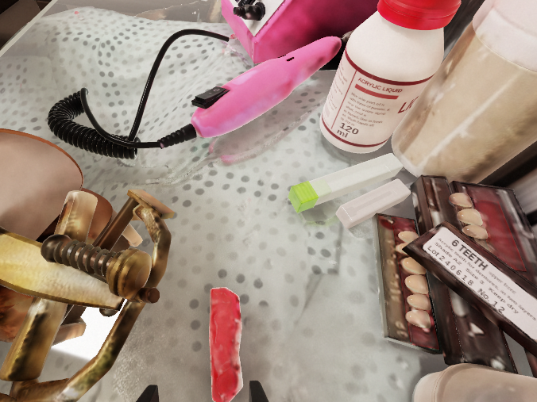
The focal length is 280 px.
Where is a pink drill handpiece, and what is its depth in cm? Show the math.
Location: (256, 84)
Edges: (265, 61), (283, 99)
Apparent size = sqrt((283 - 265)^2 + (99 - 61)^2) = 42 px
Real size: about 2.7 cm
Distance from the camera = focal length * real size / apparent size = 280 * 2.7 / 42 = 18.0 cm
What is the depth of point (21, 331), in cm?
6.6
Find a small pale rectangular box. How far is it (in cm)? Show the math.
Location: (371, 201)
Edges: (339, 219), (406, 186)
Apparent size = sqrt((406 - 339)^2 + (219 - 186)^2) = 75 px
Real size: about 4.3 cm
Distance from the camera = focal length * real size / apparent size = 280 * 4.3 / 75 = 16.1 cm
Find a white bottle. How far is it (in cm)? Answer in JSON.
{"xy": [372, 54], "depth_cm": 13.2}
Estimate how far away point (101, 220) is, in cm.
12.8
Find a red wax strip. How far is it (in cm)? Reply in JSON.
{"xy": [223, 317], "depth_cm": 12.6}
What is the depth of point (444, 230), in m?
0.13
